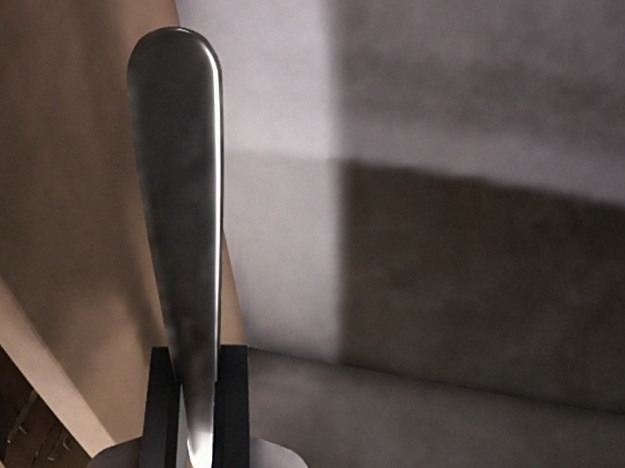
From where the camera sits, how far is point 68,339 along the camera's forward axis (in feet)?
0.367

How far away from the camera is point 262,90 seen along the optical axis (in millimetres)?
158

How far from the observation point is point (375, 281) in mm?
202

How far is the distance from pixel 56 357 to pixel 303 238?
106 mm

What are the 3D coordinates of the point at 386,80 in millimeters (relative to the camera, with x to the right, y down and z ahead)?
(21, -43, 146)

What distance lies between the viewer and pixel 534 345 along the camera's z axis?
203 mm

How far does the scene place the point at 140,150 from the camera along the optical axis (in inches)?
2.95

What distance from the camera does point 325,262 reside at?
0.202 metres

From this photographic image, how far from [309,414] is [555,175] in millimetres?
143

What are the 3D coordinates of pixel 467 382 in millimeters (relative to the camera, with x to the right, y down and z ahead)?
(71, 64, 230)

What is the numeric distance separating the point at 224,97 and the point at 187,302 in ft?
0.289

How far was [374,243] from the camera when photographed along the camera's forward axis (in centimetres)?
18.9

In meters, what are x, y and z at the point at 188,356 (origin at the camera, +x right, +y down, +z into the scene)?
(-0.024, 0.024, 0.101)

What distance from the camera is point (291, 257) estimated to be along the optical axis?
0.671 ft

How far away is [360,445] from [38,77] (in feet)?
0.613

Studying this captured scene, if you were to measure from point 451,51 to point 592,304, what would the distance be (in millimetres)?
107

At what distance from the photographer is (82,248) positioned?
11.5 centimetres
